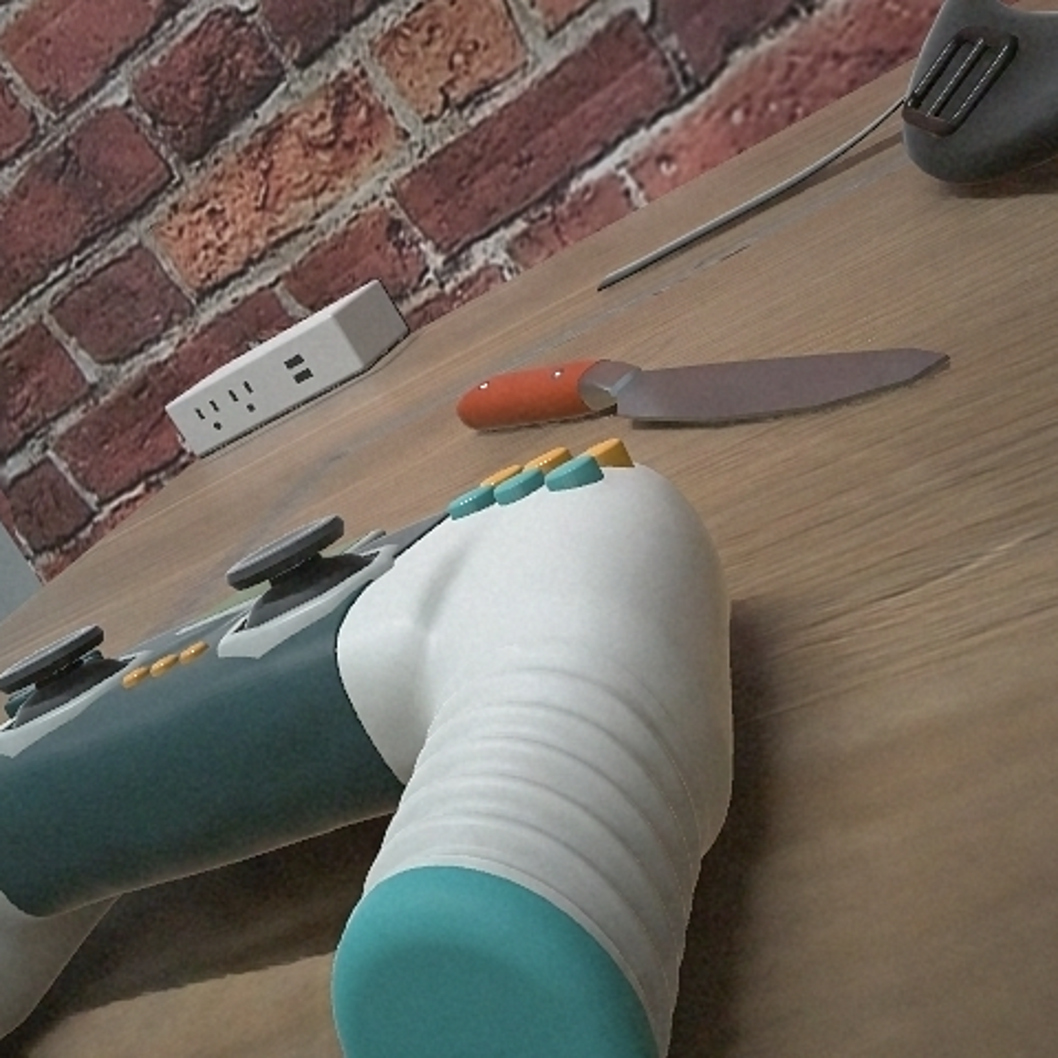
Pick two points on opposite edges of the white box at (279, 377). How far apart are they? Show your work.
Physical size: about 15.8 cm
Edges: (181, 434), (398, 309)
Size in the image = sqrt((398 - 181)^2 + (434 - 309)^2) = 250 px
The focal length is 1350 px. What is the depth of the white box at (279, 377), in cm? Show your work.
Distance = focal length * physical size / size in the image = 1350 * 15.8 / 250 = 85.3 cm
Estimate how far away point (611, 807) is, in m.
0.12
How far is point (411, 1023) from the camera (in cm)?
11.5
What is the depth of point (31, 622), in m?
0.62
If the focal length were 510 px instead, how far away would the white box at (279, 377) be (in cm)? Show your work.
Distance = focal length * physical size / size in the image = 510 * 15.8 / 250 = 32.2 cm
